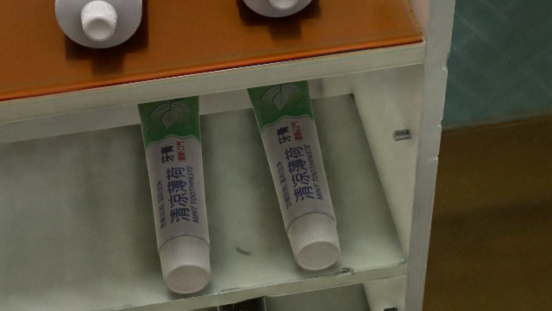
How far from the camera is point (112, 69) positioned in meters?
0.37

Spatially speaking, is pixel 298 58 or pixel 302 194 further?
pixel 302 194

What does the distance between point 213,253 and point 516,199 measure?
1.084 ft

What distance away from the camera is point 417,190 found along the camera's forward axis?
43.5cm

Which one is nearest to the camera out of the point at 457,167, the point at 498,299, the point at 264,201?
the point at 264,201

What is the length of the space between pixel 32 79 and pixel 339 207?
8.15 inches

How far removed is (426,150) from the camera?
41.6 centimetres

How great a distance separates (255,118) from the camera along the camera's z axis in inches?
22.18

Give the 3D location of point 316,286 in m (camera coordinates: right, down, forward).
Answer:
(0.022, 0.071, 0.481)

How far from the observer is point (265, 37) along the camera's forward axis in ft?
1.24

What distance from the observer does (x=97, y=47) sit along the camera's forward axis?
0.37 meters

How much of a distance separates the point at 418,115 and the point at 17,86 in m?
0.17

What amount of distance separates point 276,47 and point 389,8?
2.15 inches

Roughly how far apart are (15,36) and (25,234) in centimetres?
15.7

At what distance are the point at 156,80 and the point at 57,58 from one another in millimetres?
47

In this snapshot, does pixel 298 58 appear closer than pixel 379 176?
Yes

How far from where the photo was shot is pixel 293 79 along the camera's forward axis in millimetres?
372

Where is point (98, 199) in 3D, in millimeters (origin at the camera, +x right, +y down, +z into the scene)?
(-104, 26, 522)

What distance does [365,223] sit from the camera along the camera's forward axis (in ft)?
1.64

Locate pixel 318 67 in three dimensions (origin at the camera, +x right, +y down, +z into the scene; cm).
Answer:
(1.8, -3.7, 37.0)

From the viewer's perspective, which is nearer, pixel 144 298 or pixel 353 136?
pixel 144 298

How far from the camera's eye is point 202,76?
1.194 ft

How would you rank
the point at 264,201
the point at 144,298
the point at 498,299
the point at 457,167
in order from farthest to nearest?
1. the point at 457,167
2. the point at 498,299
3. the point at 264,201
4. the point at 144,298
